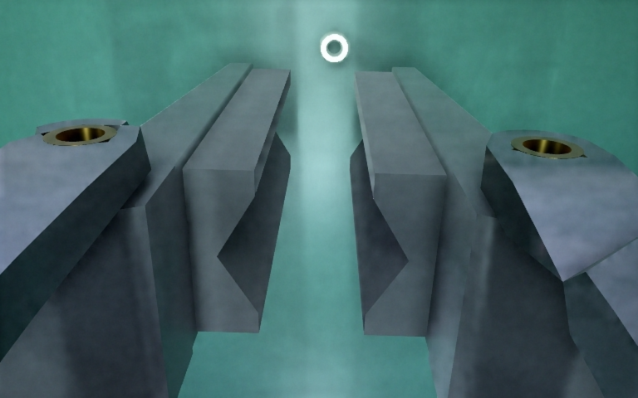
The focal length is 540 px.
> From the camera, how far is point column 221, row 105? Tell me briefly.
Approximately 7.7cm.
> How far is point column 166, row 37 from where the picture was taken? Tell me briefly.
Estimated at 11.5cm.
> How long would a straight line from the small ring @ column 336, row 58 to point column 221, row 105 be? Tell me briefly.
approx 4.4cm
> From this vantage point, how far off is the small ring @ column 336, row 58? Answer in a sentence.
The small ring @ column 336, row 58 sits about 11.4cm away.
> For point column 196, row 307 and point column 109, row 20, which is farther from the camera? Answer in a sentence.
Point column 109, row 20, it's more distant.
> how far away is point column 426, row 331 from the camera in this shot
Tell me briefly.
About 6.4cm from the camera.
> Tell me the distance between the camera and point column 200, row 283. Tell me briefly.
Depth: 6.2cm.
